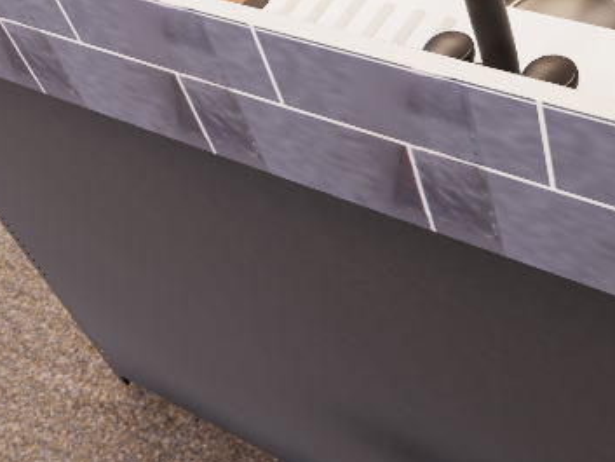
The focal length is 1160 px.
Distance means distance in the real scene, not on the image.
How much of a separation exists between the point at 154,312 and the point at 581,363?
1.388ft

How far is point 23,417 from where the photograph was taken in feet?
3.832

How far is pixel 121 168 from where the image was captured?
70.6 cm

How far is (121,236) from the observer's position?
807 mm

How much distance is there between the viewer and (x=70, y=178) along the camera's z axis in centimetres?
77.4

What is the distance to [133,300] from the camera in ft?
2.995

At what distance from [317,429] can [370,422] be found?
0.094 meters

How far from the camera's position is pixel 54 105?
2.256ft

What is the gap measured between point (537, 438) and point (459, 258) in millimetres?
166

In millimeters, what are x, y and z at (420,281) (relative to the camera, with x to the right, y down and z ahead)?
(57, 26, 594)

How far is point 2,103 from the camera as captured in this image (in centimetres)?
73.6

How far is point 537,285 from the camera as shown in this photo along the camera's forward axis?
20.86 inches

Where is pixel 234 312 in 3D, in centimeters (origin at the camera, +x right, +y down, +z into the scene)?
(-5.1, 5.6, 79.7)

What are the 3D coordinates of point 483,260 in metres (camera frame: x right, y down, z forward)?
(0.081, 0.014, 0.540)

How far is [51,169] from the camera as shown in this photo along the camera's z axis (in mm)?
782
